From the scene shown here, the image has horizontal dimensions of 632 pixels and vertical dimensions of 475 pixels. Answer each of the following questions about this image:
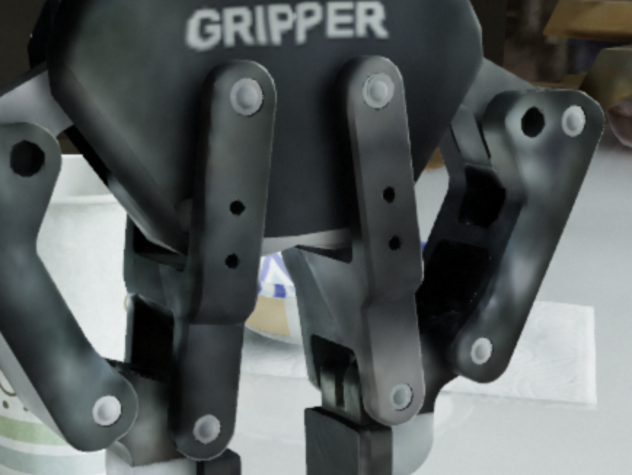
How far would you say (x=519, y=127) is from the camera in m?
0.245

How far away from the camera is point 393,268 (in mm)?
231

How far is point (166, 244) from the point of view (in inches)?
8.80

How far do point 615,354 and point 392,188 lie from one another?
18.03 inches

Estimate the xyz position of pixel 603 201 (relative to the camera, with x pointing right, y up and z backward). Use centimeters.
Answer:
(24.2, 2.9, -111.0)

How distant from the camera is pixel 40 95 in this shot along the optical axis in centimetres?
20.9

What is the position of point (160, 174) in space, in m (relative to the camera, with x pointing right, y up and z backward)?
(-0.026, 0.010, -0.214)

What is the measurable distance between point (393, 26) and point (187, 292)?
0.060 meters

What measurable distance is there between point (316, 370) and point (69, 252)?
0.584 feet

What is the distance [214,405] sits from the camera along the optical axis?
8.73 inches

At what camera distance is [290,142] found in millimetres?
225

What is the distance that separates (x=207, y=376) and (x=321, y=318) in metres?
0.036

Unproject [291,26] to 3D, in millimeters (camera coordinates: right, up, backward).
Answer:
(-4, 35, -222)

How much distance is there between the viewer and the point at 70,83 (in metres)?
0.206

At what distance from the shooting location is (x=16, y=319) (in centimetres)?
20.2

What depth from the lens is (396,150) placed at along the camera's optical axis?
0.228m
